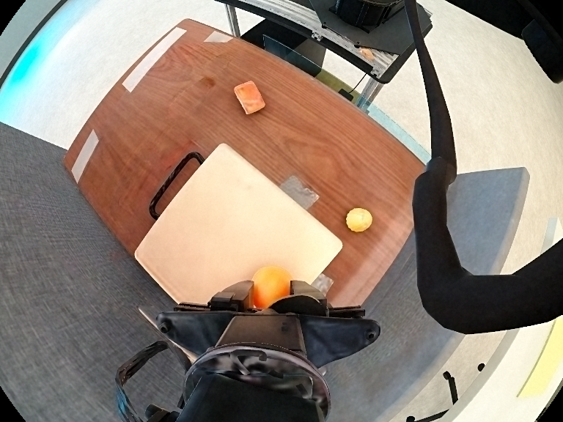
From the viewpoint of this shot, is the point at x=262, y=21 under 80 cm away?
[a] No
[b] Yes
b
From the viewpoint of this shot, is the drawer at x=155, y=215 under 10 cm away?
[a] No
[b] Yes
a
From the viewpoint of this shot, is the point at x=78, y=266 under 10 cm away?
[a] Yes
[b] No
b
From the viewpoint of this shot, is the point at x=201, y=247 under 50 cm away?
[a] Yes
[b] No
a
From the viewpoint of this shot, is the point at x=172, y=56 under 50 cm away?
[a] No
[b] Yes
b
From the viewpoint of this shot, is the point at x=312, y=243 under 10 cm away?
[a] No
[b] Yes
a
